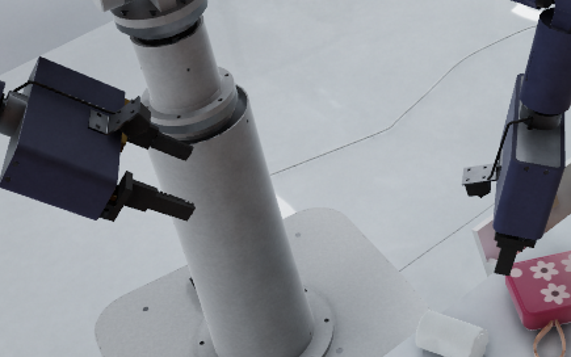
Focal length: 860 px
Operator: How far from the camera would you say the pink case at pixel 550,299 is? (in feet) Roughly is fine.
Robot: about 3 ft
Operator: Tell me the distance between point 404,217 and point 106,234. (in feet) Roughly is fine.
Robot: about 3 ft
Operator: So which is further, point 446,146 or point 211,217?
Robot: point 446,146
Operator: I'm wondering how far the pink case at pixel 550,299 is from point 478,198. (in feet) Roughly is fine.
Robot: about 4 ft
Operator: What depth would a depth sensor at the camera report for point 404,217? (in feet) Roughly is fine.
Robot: about 7 ft
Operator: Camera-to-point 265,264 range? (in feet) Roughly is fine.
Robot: about 4 ft
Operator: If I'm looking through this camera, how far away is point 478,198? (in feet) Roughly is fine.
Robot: about 7 ft
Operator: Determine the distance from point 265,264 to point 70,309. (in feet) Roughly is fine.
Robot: about 3 ft
